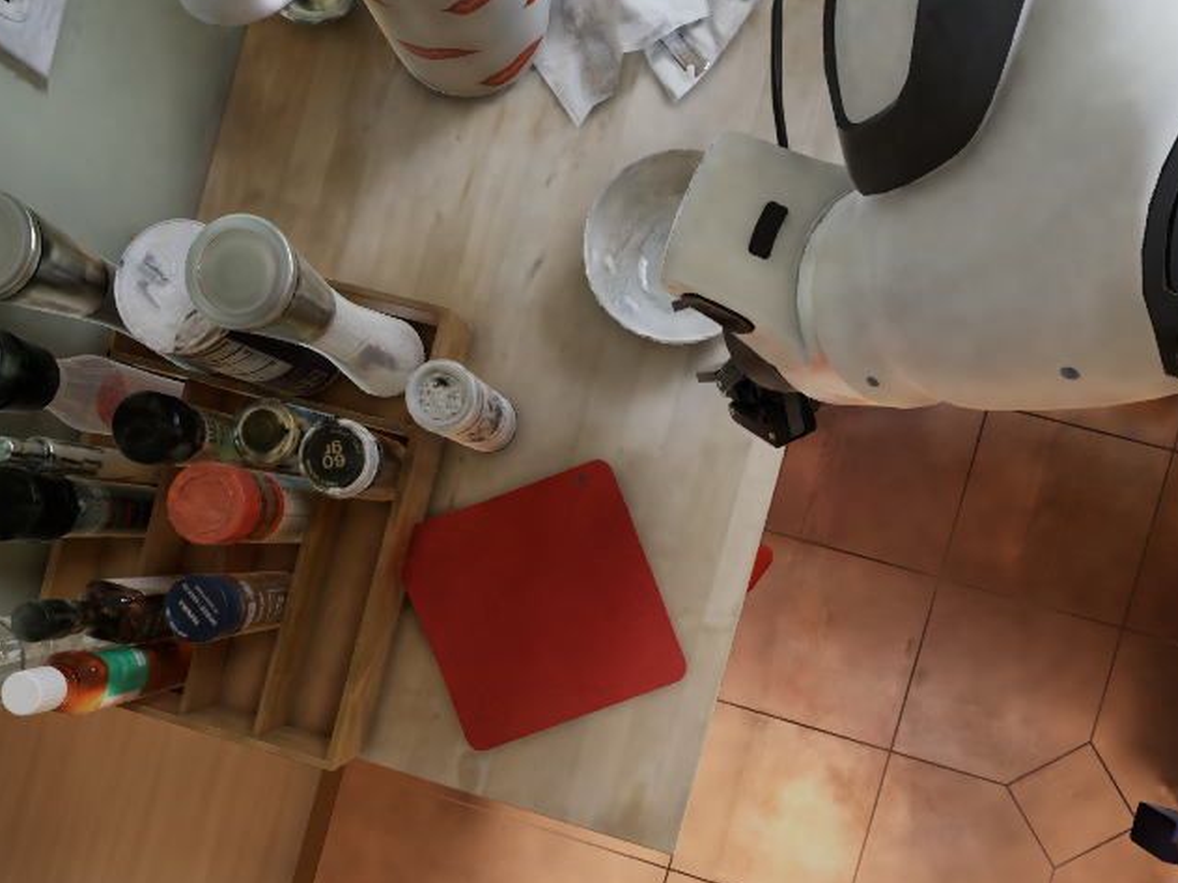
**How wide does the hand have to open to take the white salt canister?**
4.7cm

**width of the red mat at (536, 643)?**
19.0cm

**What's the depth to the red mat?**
58.1cm

